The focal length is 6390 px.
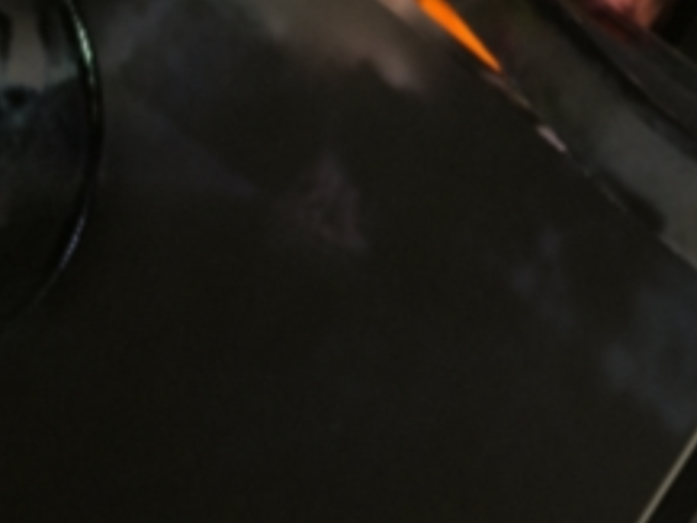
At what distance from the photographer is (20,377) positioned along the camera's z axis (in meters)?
1.015

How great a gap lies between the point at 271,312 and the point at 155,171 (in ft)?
0.099

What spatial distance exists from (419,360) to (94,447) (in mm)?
62

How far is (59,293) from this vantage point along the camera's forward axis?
1.010m

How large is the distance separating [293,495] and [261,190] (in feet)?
0.156

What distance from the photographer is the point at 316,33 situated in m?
0.981

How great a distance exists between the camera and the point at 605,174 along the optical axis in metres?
0.904

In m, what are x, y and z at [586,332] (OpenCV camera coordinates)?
(0.036, 0.011, 0.960)

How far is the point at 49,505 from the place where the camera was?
1.014m

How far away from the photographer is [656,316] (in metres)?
0.953

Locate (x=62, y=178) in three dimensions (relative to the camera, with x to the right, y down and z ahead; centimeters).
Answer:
(-4.5, -1.3, 99.8)

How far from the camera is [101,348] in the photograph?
1007mm

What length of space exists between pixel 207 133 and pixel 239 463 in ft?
0.170

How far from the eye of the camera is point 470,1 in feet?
3.059

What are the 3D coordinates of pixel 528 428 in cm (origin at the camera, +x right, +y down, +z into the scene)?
(2.7, 2.5, 96.6)

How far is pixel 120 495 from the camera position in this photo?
1007mm
